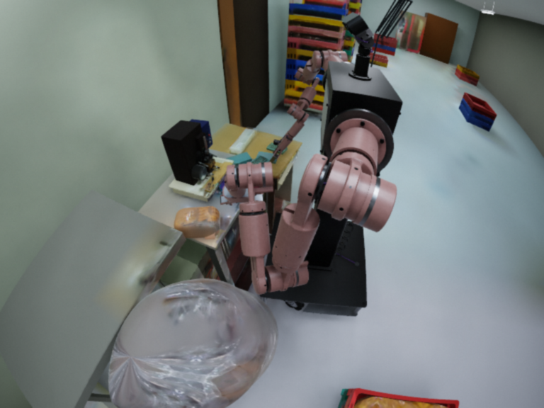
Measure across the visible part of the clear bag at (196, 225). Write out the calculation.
True size ≈ 11.9 cm
Edge pixels: (196, 206), (196, 237)
Apparent size = 237 - 206 = 31 px
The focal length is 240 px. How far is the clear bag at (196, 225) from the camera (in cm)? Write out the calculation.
Distance from the camera = focal length · true size / apparent size = 240 · 11.9 / 31 = 92.1 cm
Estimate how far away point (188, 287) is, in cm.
69.5
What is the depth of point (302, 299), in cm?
117.3
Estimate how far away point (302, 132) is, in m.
2.851
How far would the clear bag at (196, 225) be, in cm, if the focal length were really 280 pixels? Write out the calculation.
Distance from the camera = focal length · true size / apparent size = 280 · 11.9 / 31 = 107.5 cm
